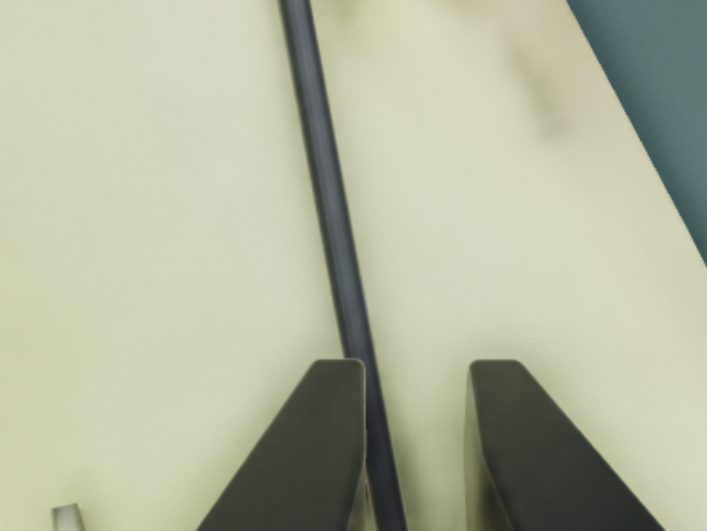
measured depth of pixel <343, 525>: 10.2 centimeters
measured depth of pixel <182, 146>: 13.3 centimeters
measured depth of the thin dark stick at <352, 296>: 13.0 centimeters
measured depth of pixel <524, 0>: 13.6 centimeters
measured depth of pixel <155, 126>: 13.3 centimeters
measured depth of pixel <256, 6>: 13.4 centimeters
